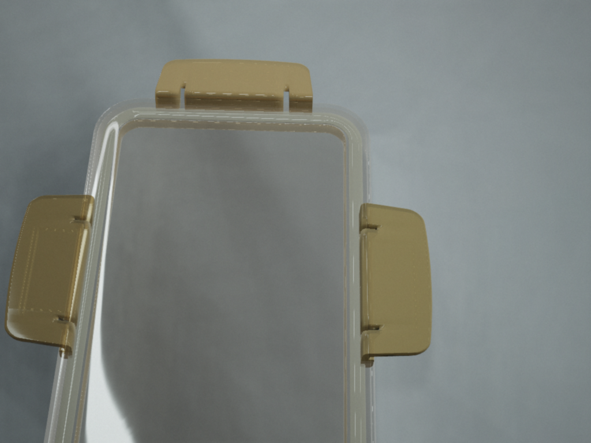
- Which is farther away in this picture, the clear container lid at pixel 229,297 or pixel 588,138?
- Pixel 588,138.
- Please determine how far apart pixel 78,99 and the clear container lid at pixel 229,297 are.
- 0.128 m.
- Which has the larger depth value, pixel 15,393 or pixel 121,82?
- Pixel 121,82.
